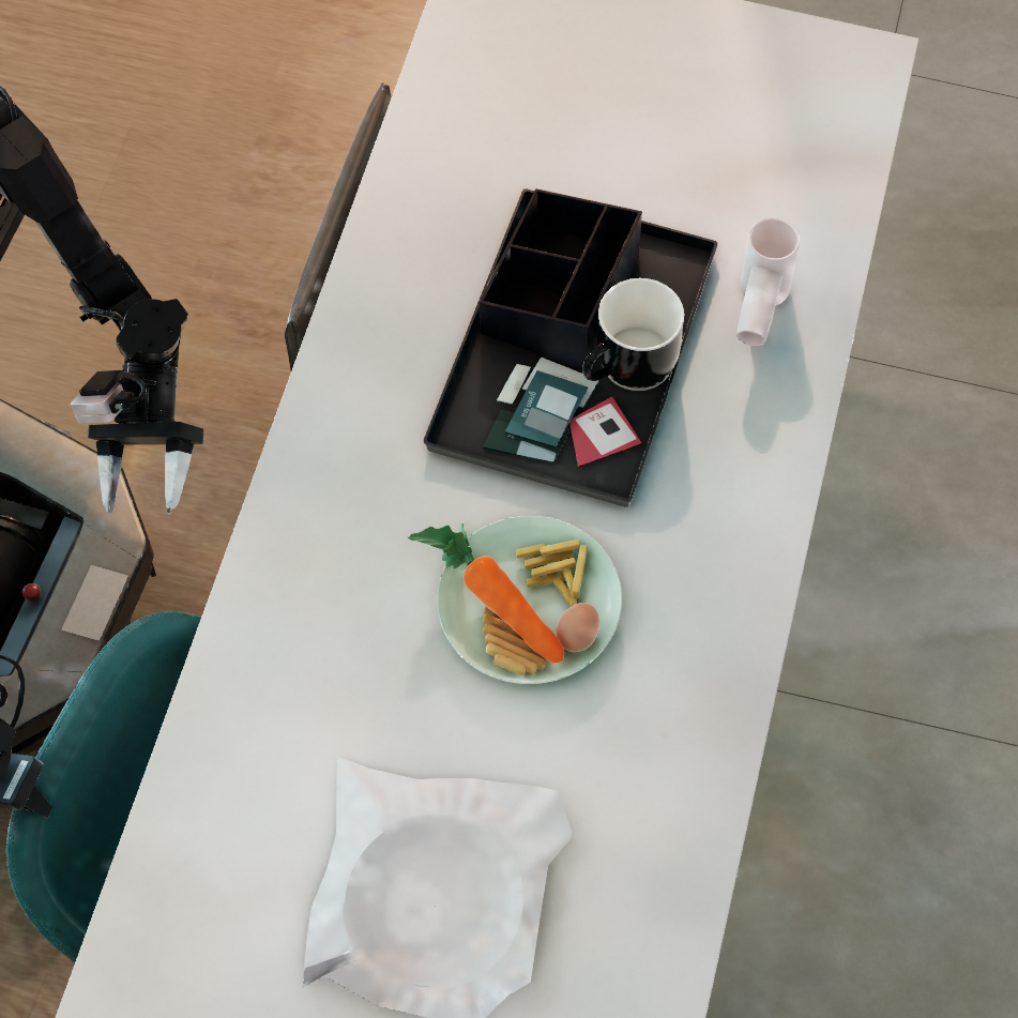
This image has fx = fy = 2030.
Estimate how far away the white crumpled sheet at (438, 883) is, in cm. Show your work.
True span ≈ 23.8 cm
Edge pixels: (416, 1014), (457, 778)
Apparent span = √((457 - 416)² + (1014 - 778)²) = 240 px
Depth = focal length · true span / apparent span = 2030 · 23.8 / 240 = 201.3 cm
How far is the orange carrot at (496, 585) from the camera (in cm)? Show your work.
True span ≈ 18.0 cm
Edge pixels: (431, 526), (560, 643)
Apparent span = √((560 - 431)² + (643 - 526)²) = 174 px
Depth = focal length · true span / apparent span = 2030 · 18.0 / 174 = 210.0 cm
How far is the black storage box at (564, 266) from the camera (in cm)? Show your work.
True span ≈ 18.7 cm
Edge pixels: (525, 349), (596, 201)
Apparent span = √((596 - 525)² + (349 - 201)²) = 164 px
Depth = focal length · true span / apparent span = 2030 · 18.7 / 164 = 231.5 cm
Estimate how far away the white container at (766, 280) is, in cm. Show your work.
True span ≈ 14.7 cm
Edge pixels: (756, 345), (777, 218)
Apparent span = √((777 - 756)² + (345 - 218)²) = 129 px
Depth = focal length · true span / apparent span = 2030 · 14.7 / 129 = 231.3 cm
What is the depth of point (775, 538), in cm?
220.6
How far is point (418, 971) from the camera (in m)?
1.956
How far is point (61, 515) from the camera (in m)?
2.852
